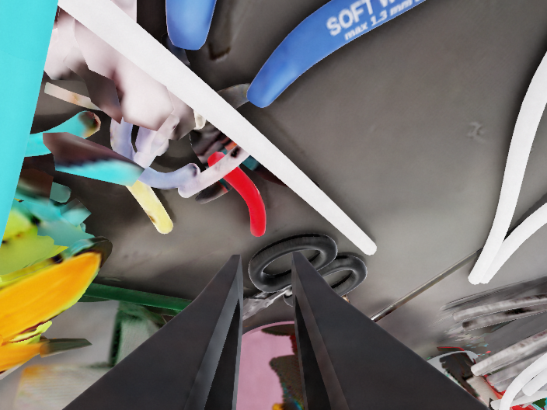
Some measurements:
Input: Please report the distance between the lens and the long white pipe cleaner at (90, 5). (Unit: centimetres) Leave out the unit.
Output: 6.3
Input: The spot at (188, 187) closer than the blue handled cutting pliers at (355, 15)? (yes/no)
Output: No
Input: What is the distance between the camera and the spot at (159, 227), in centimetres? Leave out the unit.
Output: 13.5
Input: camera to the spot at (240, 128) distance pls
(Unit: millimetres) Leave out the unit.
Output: 92
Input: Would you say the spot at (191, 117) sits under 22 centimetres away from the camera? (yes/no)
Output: Yes
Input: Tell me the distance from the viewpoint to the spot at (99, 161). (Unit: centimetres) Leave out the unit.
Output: 8.2
